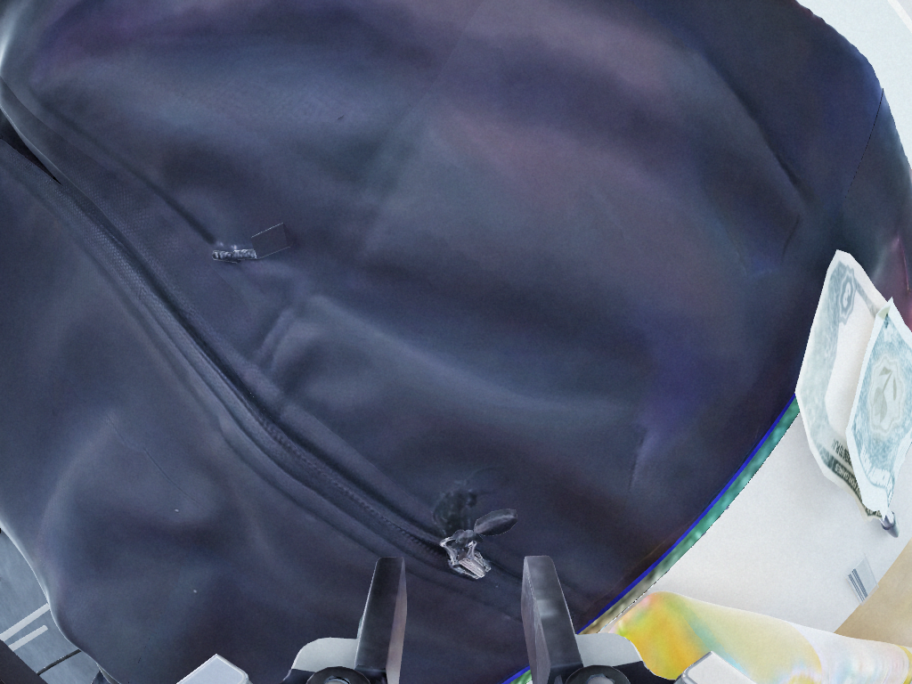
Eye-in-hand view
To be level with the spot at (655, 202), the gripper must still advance 0.8 inches.
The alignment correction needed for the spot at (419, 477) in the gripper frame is 0.5 inches left and 0.8 inches up.
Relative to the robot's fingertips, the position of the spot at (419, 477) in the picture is higher.
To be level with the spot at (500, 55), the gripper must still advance 0.6 inches.
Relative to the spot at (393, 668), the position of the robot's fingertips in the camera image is higher.
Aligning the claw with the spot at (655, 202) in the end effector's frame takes 2.0 inches right and 3.9 inches up.
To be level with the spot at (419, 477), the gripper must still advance 0.9 inches.
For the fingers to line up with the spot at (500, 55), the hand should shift 0.4 inches right.
